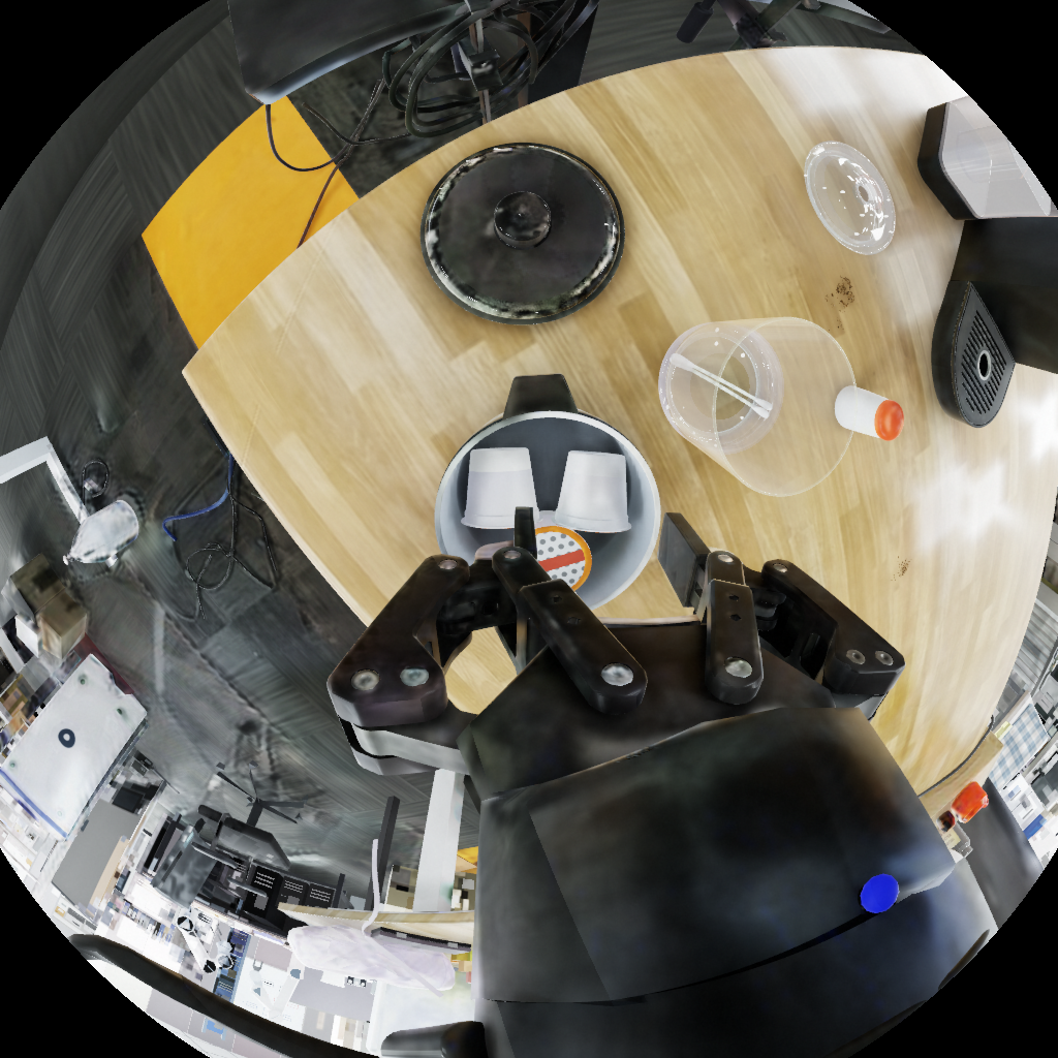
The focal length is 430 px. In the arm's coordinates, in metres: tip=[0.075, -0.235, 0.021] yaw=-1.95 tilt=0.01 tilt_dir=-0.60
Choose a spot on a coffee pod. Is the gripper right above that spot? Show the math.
Coffee pod: at (607, 506)
Going straight down, the gripper lands at: (576, 472)
Error right in the picture ~ 0.018 m
Error up in the picture ~ -0.016 m
Picture right, in the arm's axes = (cos(yaw), sin(yaw)) = (cos(-1.95), sin(-1.95)) = (-0.370, -0.929)
Picture up, in the arm's axes = (-sin(yaw), cos(yaw)) = (0.929, -0.370)
Move = error right * picture right + error up * picture up = 0.018 * (-0.370, -0.929) + (-0.016) * (0.929, -0.370) = (-0.022, -0.011) m
Goal = tip + move = (0.075, -0.235) + (-0.022, -0.011) = (0.053, -0.246) m
Distance to move = sqrt((-0.022)**2 + (-0.011)**2) = 0.025 m
Lined up (within 0.02 m)? 0.025 >= 0.02, so no
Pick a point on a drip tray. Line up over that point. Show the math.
Drip tray: at (975, 393)
Going straight down, the gripper lands at: (576, 472)
Error right in the picture ~ 0.368 m
Error up in the picture ~ 0.105 m
Picture right, in the arm's axes = (cos(yaw), sin(yaw)) = (cos(-1.95), sin(-1.95)) = (-0.370, -0.929)
Picture up, in the arm's axes = (-sin(yaw), cos(yaw)) = (0.929, -0.370)
Move = error right * picture right + error up * picture up = 0.368 * (-0.370, -0.929) + 0.105 * (0.929, -0.370) = (-0.039, -0.381) m
Goal = tip + move = (0.075, -0.235) + (-0.039, -0.381) = (0.036, -0.616) m
Distance to move = sqrt((-0.039)**2 + (-0.381)**2) = 0.383 m
Lined up before moving (within 0.02 m)? 0.383 >= 0.02, so no
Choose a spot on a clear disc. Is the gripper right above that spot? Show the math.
Clear disc: at (856, 214)
Going straight down, the gripper lands at: (576, 472)
Error right in the picture ~ 0.200 m
Error up in the picture ~ 0.208 m
Picture right, in the arm's axes = (cos(yaw), sin(yaw)) = (cos(-1.95), sin(-1.95)) = (-0.370, -0.929)
Picture up, in the arm's axes = (-sin(yaw), cos(yaw)) = (0.929, -0.370)
Move = error right * picture right + error up * picture up = 0.200 * (-0.370, -0.929) + 0.208 * (0.929, -0.370) = (0.119, -0.263) m
Goal = tip + move = (0.075, -0.235) + (0.119, -0.263) = (0.194, -0.498) m
Distance to move = sqrt(0.119**2 + (-0.263)**2) = 0.289 m
Lined up (within 0.02 m)? 0.289 >= 0.02, so no
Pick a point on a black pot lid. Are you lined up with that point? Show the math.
Black pot lid: at (509, 260)
Going straight down, the gripper lands at: (576, 472)
Error right in the picture ~ -0.042 m
Error up in the picture ~ 0.122 m
Picture right, in the arm's axes = (cos(yaw), sin(yaw)) = (cos(-1.95), sin(-1.95)) = (-0.370, -0.929)
Picture up, in the arm's axes = (-sin(yaw), cos(yaw)) = (0.929, -0.370)
Move = error right * picture right + error up * picture up = -0.042 * (-0.370, -0.929) + 0.122 * (0.929, -0.370) = (0.129, -0.006) m
Goal = tip + move = (0.075, -0.235) + (0.129, -0.006) = (0.204, -0.241) m
Distance to move = sqrt(0.129**2 + (-0.006)**2) = 0.129 m
Lined up (within 0.02 m)? 0.129 >= 0.02, so no
